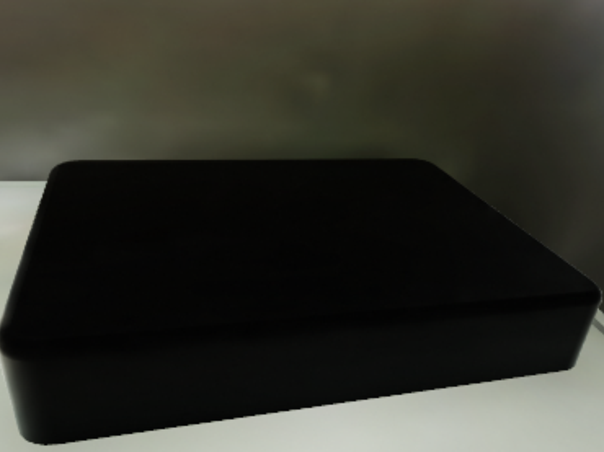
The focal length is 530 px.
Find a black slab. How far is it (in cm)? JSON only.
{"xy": [123, 289], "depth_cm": 13.8}
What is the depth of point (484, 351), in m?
0.161
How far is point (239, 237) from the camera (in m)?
0.167
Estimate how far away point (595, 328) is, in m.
0.203
